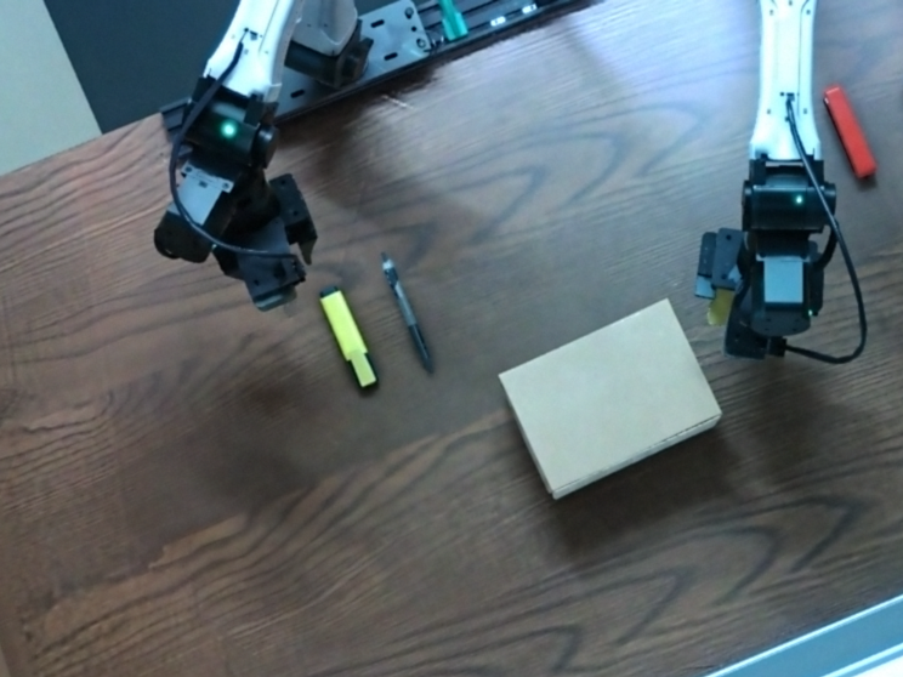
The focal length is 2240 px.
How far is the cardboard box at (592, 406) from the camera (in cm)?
235.9
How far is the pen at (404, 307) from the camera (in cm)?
247.8
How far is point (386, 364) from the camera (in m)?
2.456
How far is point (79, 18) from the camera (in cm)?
326.1
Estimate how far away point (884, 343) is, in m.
2.462
